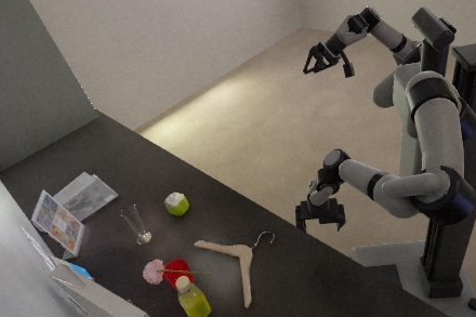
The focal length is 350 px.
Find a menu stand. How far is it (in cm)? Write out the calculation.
Position in the image: (67, 225)
Endpoints: (34, 208), (80, 248)
Apparent span = sqrt((80 - 34)**2 + (248 - 208)**2) = 61 px
Physical span ~ 21.7 cm
Distance = focal length * physical span / apparent span = 350 * 21.7 / 61 = 124.5 cm
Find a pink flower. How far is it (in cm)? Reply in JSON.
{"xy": [153, 273], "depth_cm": 99.1}
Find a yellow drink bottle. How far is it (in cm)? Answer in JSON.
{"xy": [198, 303], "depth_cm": 90.6}
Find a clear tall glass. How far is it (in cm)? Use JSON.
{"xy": [143, 236], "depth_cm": 121.3}
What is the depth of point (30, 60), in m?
1.706
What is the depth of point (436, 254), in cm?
130.2
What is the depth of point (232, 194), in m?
1.329
